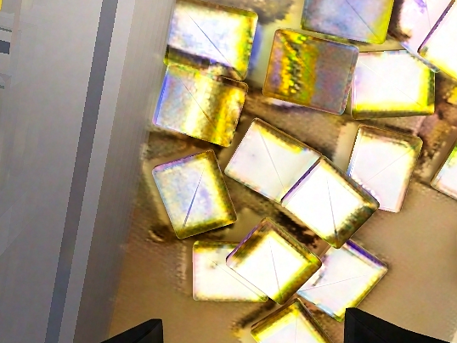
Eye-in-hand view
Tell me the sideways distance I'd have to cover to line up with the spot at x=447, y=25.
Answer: 2.8 in to the right
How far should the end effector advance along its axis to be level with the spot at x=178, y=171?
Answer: 4.5 in
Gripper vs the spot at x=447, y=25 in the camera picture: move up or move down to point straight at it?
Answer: Up
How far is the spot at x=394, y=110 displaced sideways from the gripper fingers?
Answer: 2.1 in to the right
